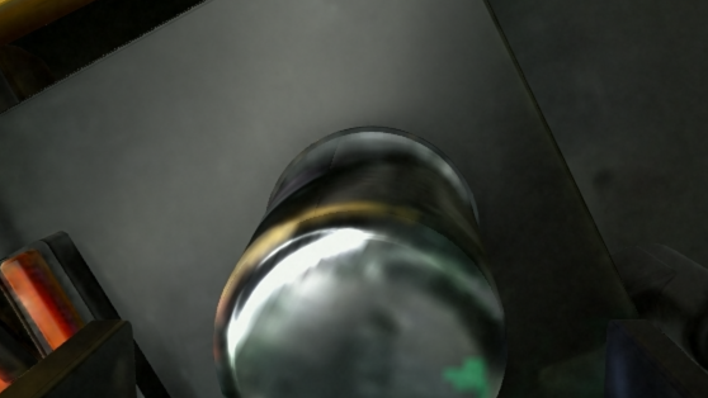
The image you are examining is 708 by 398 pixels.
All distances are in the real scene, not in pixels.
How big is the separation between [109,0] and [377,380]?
0.93m

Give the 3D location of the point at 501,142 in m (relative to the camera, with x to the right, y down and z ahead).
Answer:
(0.044, -0.017, 0.192)

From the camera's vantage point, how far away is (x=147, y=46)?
19.3 cm

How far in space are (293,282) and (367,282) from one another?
12 mm

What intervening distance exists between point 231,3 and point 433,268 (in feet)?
0.39

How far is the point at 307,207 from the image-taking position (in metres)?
0.11

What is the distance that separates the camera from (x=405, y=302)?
0.346ft

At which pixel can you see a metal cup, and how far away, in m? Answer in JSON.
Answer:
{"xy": [302, 327], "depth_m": 0.107}

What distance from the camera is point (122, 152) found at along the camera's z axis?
199mm

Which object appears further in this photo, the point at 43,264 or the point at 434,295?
the point at 43,264

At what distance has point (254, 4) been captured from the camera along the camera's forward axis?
18.9 centimetres

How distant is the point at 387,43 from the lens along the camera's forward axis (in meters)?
0.19

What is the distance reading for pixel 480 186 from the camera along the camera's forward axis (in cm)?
19.4

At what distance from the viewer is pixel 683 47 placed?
2.896 feet

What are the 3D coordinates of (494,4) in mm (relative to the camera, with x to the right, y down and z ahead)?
(193, -268, 888)

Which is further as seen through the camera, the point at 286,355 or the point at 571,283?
the point at 571,283

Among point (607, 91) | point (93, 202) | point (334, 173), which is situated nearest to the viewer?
point (334, 173)

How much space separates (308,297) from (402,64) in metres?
0.10
